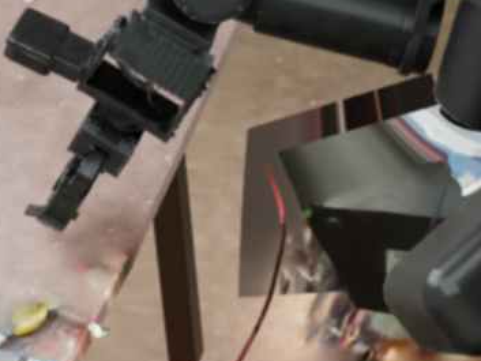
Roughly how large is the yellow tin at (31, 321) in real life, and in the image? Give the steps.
Physical size ≈ 3.9 cm
Endpoints: (12, 321), (52, 321)
Size in pixels = 52 - 12 = 40 px
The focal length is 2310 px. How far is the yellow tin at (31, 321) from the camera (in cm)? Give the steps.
Depth = focal length * physical size / size in pixels = 2310 * 3.9 / 40 = 225.2 cm
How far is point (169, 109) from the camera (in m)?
2.130
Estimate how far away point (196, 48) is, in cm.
208.8
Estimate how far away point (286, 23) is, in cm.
203.5
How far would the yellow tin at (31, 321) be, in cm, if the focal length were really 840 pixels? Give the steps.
Depth = focal length * physical size / size in pixels = 840 * 3.9 / 40 = 81.9 cm
